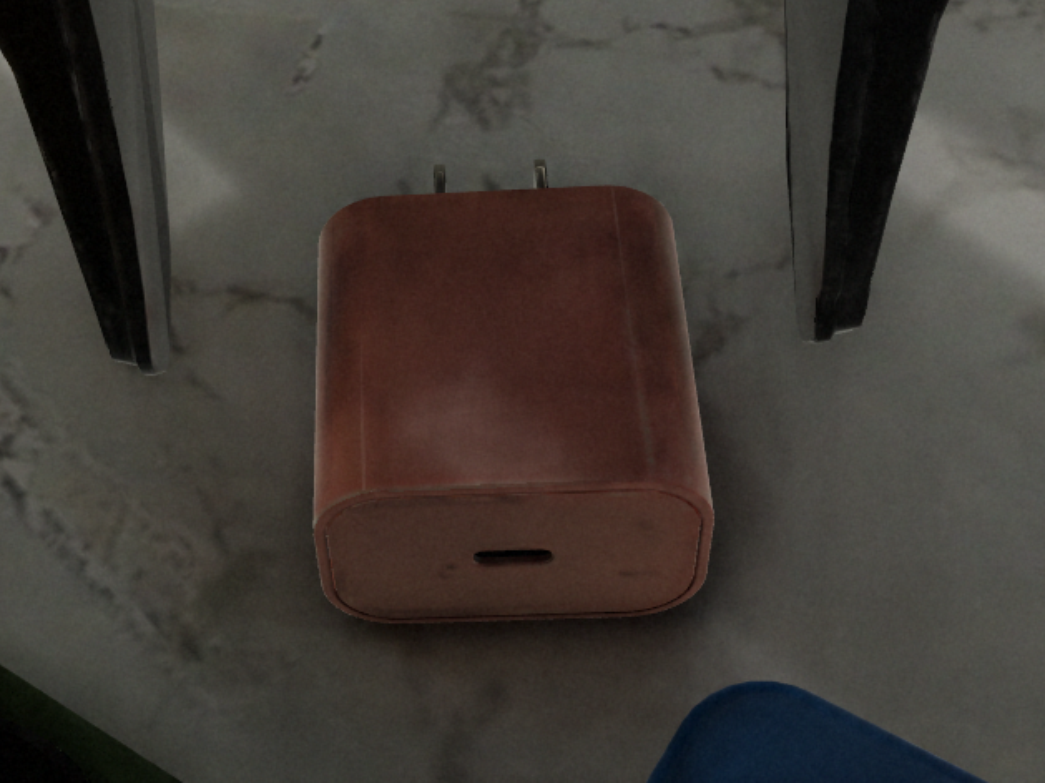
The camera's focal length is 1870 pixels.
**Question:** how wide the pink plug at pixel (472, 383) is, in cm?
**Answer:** roughly 4.1 cm

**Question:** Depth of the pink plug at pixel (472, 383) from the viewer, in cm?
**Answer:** Around 20.1 cm.

